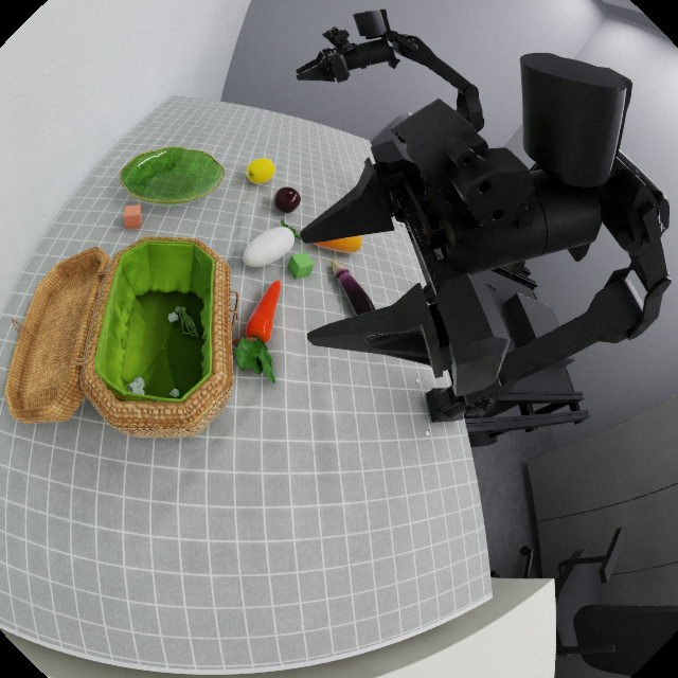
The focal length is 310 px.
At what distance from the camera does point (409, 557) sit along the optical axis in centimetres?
38.7

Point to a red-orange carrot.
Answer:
(263,320)

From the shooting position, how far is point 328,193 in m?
0.794

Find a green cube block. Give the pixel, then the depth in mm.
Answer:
(298, 266), 554 mm

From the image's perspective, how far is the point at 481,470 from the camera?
1.436 m

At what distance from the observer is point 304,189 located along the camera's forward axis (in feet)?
2.494

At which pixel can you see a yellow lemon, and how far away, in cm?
[261, 173], 64.9 cm

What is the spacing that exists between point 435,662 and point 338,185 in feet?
3.773

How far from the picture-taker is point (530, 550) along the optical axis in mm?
1185

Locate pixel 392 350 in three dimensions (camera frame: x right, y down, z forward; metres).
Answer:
(0.031, 0.006, 0.174)

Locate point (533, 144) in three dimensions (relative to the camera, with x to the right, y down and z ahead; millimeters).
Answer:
(103, -103, 118)

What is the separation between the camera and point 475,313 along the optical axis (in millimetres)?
121

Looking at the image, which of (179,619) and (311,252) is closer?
(179,619)

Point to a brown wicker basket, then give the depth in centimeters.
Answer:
(159, 327), 41.2 centimeters

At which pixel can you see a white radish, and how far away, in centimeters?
(270,243), 52.6 centimeters

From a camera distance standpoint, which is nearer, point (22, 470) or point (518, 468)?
point (22, 470)

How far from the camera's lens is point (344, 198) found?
211mm

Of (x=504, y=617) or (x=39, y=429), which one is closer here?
(x=39, y=429)

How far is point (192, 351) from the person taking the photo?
16.41 inches

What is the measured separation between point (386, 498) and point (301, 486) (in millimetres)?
137

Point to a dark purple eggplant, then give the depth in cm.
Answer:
[340,271], 60.0 cm

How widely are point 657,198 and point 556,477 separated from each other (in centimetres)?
180.2

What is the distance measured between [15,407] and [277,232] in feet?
1.707
